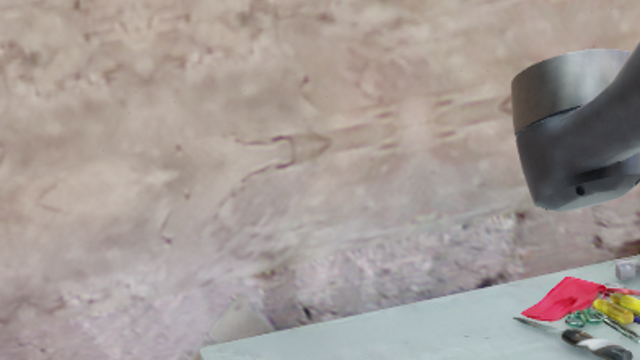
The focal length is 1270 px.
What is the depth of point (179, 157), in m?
1.78
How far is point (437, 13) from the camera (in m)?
1.78
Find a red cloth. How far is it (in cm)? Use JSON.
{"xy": [577, 298], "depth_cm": 174.9}
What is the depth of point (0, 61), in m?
1.70
